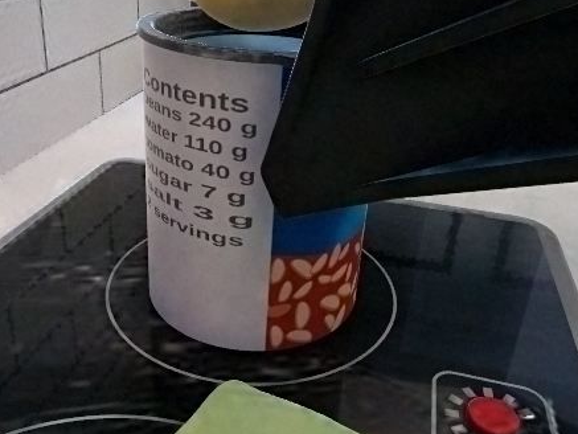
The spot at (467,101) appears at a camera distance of 9.8 cm.
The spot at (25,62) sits 26.3 cm from the camera.
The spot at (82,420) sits 14.0 cm from the camera.
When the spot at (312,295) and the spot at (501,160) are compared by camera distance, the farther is the spot at (312,295).
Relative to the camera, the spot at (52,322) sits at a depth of 17.0 cm.
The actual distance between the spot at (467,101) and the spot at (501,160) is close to 1.2 cm.
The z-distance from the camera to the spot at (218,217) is 14.6 cm.
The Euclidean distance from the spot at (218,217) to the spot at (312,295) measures 3.4 cm.
